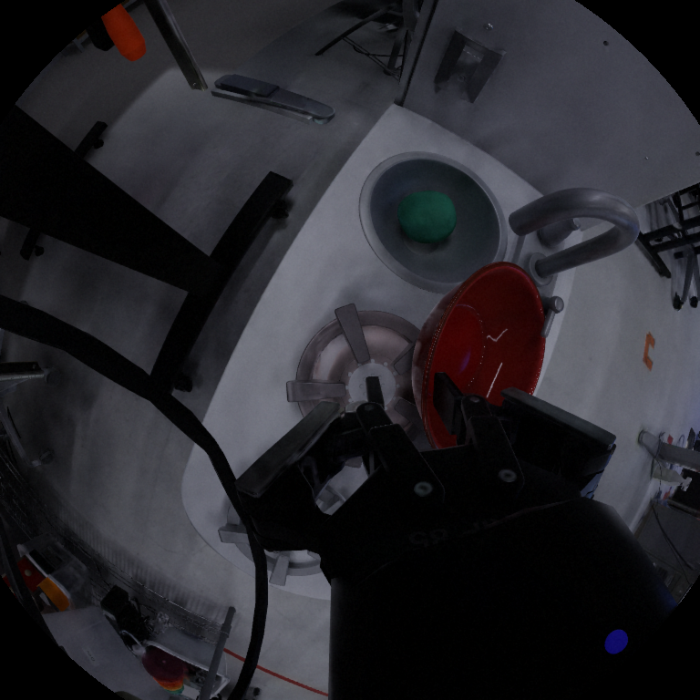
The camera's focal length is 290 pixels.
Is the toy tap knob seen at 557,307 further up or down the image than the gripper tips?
Up.

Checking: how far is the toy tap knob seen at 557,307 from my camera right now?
7.8 inches.

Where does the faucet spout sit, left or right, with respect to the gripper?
Right.

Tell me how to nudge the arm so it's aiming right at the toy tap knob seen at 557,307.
Right 5.7 inches and up 1.9 inches.

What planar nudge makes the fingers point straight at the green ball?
Right 2.1 inches and up 4.9 inches.

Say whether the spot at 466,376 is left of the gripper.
No.

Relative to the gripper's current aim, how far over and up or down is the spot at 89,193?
Left 11.7 inches and up 6.8 inches.

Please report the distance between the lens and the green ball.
10.3 inches.

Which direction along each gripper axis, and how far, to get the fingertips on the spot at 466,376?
Right 3.0 inches, down 1.0 inches and forward 3.2 inches.

